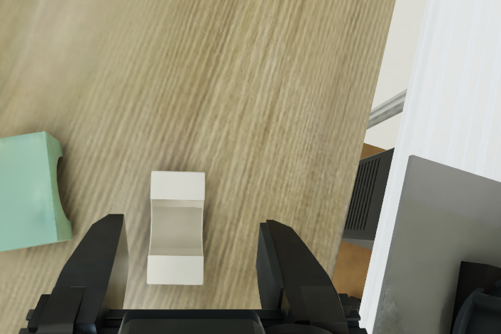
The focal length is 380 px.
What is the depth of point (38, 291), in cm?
22.3
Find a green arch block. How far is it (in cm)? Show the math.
Pixel: (21, 164)
Endpoints: (23, 134), (36, 245)
Size in the image = sqrt((36 - 23)^2 + (245 - 134)^2) = 112 px
Actual size ≈ 6.1 cm
Depth = focal length * actual size / size in the image = 380 * 6.1 / 112 = 20.7 cm
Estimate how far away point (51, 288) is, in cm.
22.4
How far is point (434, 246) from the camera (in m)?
0.238
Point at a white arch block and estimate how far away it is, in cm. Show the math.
Pixel: (184, 188)
Endpoints: (175, 284), (177, 171)
Size in the image = sqrt((177 - 175)^2 + (284 - 171)^2) = 113 px
Actual size ≈ 6.0 cm
Depth = focal length * actual size / size in the image = 380 * 6.0 / 113 = 20.2 cm
